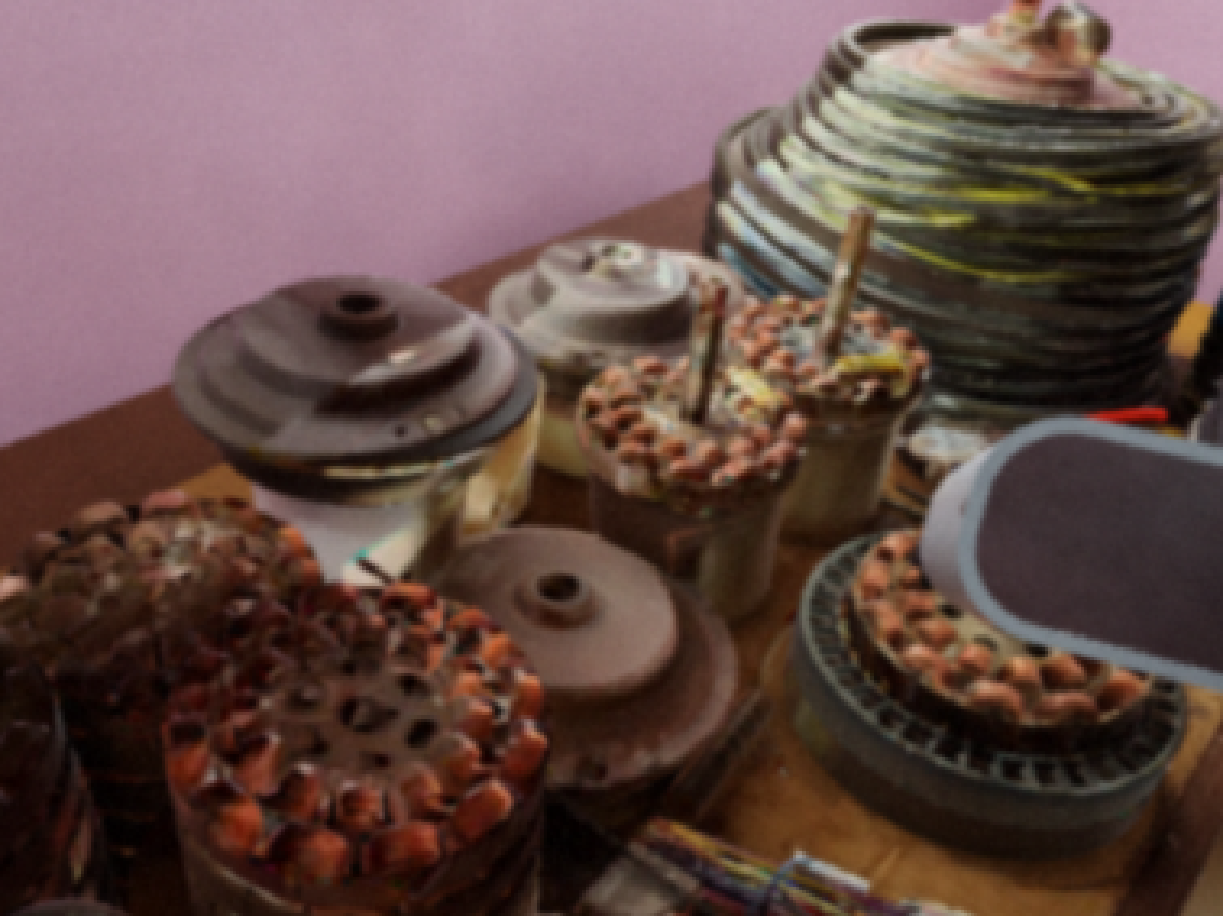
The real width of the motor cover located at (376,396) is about 16.5 cm.
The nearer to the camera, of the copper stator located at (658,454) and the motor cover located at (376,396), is the motor cover.
